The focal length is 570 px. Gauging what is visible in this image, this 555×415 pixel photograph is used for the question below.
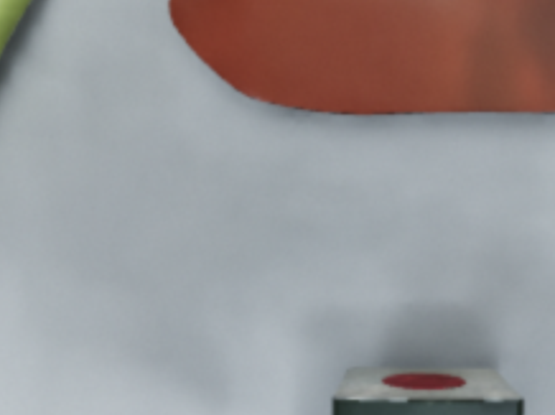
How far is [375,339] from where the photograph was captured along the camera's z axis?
137 mm

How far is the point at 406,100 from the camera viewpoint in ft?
0.454

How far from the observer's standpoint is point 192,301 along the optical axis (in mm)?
147

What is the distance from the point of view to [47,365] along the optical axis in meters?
0.155

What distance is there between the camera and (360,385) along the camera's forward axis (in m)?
0.112

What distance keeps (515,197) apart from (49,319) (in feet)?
0.433

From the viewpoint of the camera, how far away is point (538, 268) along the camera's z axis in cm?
13.0

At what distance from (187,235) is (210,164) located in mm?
19

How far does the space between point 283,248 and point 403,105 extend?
4.6 cm

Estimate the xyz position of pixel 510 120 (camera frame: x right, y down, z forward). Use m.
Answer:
(0.058, -0.023, 0.136)

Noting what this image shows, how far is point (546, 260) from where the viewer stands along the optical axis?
130mm

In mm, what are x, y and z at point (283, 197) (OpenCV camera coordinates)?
(2, -3, 145)

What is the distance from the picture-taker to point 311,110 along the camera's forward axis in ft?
0.471

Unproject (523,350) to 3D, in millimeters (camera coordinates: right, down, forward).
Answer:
(60, 35, 129)

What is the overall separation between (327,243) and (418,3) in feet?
0.218

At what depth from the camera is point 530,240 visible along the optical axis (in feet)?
0.431
